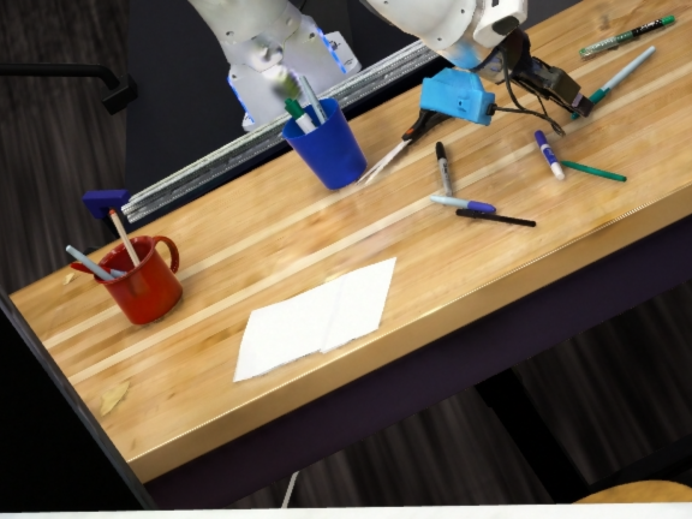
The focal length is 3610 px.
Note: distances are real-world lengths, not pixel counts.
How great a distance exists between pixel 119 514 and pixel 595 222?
101.6 centimetres

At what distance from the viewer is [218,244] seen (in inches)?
184.16

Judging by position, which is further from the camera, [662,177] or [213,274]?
[213,274]

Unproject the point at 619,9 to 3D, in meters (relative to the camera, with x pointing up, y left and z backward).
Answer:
(0.320, -0.349, -4.601)

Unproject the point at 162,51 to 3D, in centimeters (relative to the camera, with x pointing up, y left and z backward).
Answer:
(31.3, 27.5, -542.1)

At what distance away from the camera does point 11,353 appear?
12.478 feet

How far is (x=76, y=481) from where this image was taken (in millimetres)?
3887

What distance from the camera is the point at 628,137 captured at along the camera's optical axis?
4.306 m

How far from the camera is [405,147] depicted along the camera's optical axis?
461.2 centimetres

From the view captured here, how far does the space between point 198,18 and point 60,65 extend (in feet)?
0.841

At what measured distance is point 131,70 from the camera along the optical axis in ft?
17.801

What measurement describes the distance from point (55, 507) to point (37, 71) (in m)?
1.497

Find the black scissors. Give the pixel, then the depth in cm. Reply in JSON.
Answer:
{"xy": [417, 129], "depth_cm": 460.1}

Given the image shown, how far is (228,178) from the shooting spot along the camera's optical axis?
16.173ft

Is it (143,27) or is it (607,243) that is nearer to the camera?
(607,243)

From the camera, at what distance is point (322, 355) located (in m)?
4.280

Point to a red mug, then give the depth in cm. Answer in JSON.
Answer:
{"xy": [143, 299], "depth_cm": 457.2}

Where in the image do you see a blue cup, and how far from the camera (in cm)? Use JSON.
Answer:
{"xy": [338, 149], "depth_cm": 458.1}

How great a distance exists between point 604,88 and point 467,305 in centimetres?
37.6

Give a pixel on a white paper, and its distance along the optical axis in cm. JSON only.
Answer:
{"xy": [340, 314], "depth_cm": 433.2}

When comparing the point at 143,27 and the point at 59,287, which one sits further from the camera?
the point at 143,27
